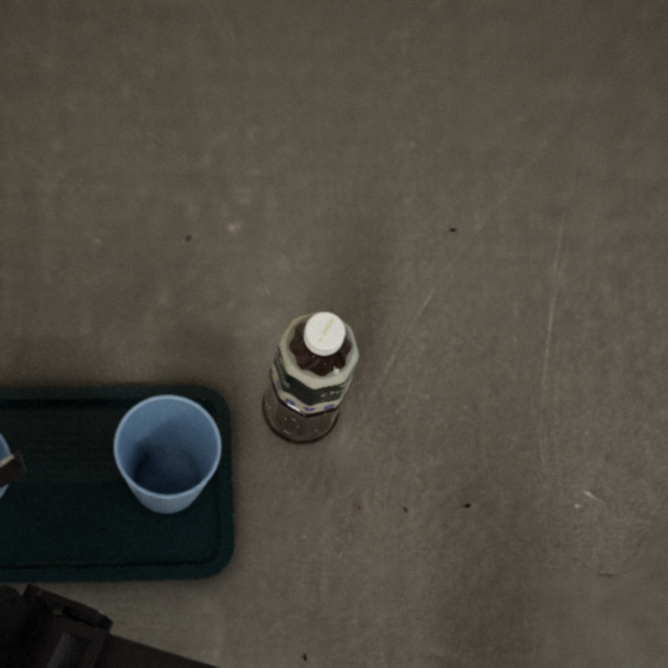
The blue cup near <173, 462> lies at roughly 1.99 m from the camera.
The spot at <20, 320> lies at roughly 2.02 m from the camera.
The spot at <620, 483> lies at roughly 2.03 m from the camera.
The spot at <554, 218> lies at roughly 2.10 m from the camera.
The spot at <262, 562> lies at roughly 1.98 m from the camera.
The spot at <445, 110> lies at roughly 2.12 m from the camera.
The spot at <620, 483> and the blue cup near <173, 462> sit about 0.37 m from each other.
